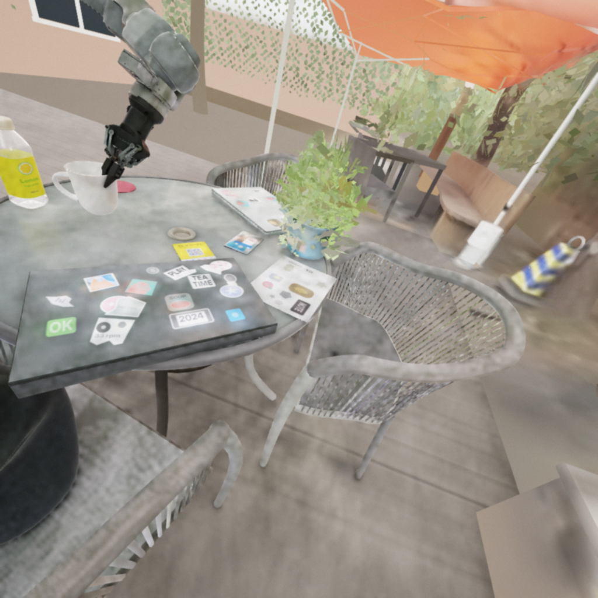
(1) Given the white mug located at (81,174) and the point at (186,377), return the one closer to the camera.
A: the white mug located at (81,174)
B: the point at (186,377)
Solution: A
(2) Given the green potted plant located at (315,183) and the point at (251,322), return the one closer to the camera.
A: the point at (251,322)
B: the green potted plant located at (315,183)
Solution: A
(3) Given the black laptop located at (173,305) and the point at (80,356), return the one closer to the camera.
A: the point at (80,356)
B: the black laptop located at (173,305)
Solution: A
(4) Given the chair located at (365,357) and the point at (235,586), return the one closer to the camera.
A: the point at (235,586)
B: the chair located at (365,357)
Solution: B
